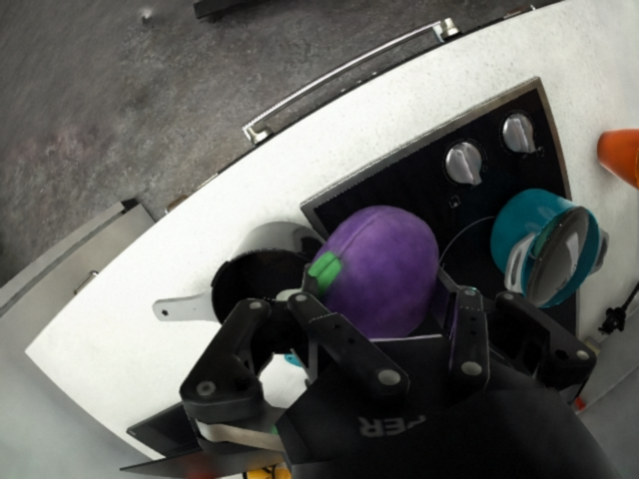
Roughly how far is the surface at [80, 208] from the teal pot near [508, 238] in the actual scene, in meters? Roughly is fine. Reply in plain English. Straight line: 1.66 m.
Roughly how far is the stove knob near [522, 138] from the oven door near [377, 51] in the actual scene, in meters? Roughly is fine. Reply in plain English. Straight line: 0.35 m.
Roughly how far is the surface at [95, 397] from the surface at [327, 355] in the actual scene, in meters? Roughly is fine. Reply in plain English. Straight line: 0.65 m.
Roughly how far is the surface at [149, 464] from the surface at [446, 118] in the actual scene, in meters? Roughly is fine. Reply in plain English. Straight line: 0.66 m.
